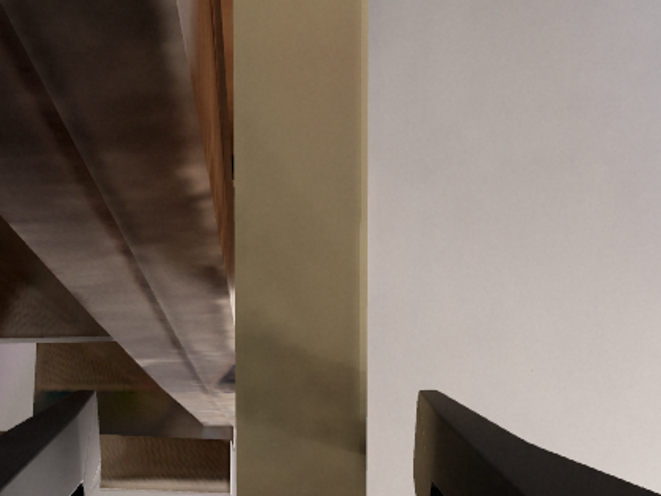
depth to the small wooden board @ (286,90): 15.0cm
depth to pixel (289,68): 14.9cm
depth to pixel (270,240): 15.2cm
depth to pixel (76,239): 25.2cm
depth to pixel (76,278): 29.5cm
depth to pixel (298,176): 15.1cm
